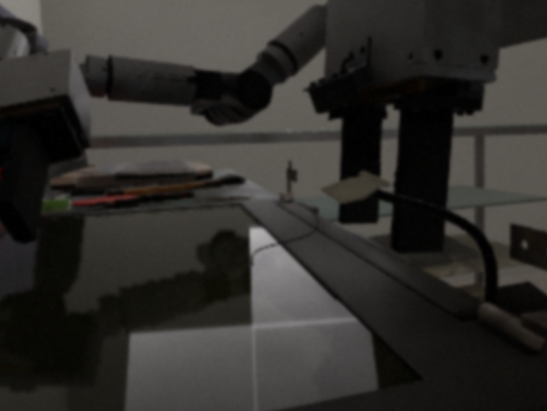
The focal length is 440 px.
3D dist the spot at pixel x=52, y=257 to the spot at pixel x=397, y=406: 22.0cm
measured distance the spot at pixel x=450, y=123 to the spot at pixel x=142, y=319: 18.1cm
depth of the spot at pixel x=383, y=25: 23.4cm
